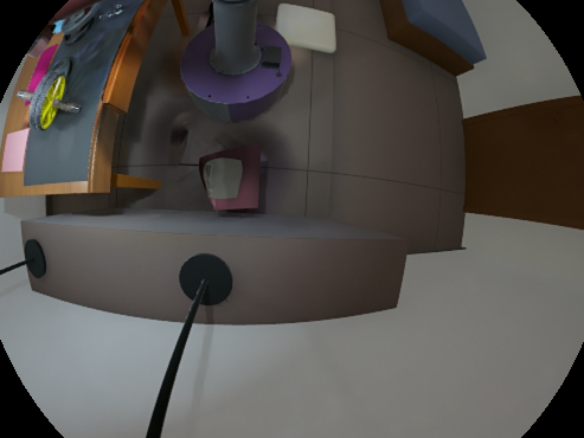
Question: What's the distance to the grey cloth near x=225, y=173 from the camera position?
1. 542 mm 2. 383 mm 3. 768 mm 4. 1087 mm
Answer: 3.

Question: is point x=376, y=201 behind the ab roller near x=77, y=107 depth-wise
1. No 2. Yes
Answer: 2.

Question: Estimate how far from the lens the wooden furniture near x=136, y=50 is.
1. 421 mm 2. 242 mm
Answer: 1.

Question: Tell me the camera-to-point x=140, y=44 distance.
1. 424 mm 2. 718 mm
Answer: 1.

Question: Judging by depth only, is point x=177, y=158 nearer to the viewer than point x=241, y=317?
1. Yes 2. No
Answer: 2.

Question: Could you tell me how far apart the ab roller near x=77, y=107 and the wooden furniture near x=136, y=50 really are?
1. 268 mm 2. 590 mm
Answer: 1.

